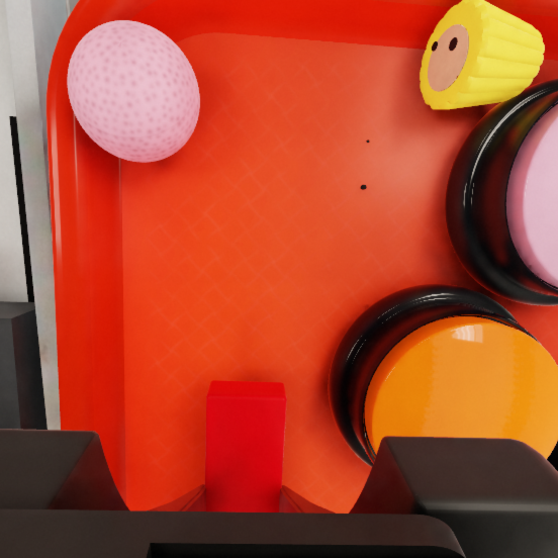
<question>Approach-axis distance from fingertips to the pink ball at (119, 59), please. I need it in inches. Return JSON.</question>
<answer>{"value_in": 0.5}</answer>
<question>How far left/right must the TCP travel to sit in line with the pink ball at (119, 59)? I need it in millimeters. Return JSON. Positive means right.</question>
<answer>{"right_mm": -30}</answer>
